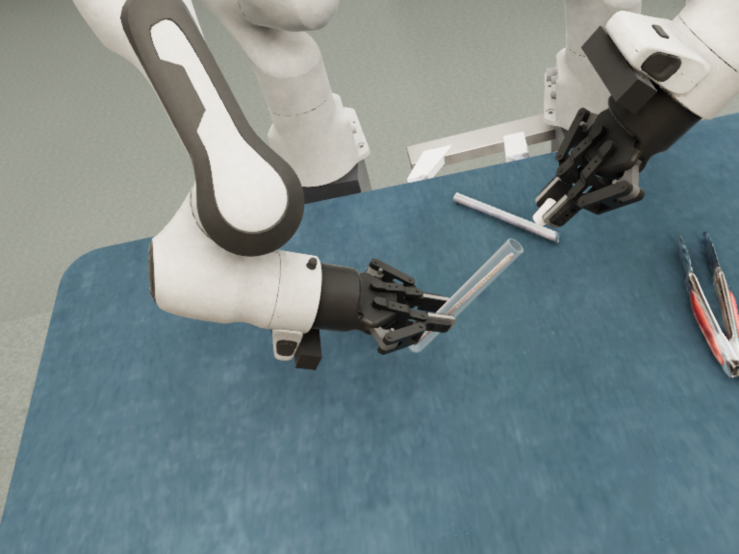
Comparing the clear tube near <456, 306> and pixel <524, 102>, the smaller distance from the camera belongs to the clear tube near <456, 306>.
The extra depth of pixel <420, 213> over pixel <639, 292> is 19.1 centimeters.
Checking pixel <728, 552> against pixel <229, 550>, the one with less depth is pixel <728, 552>.
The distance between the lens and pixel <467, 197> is 111.9 centimeters.
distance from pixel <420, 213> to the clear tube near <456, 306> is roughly 34.4 centimeters
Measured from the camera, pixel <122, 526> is 87.0 centimeters away.
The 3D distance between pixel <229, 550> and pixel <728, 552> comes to 54.1 centimeters.
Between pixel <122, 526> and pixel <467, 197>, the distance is 68.2 centimeters.
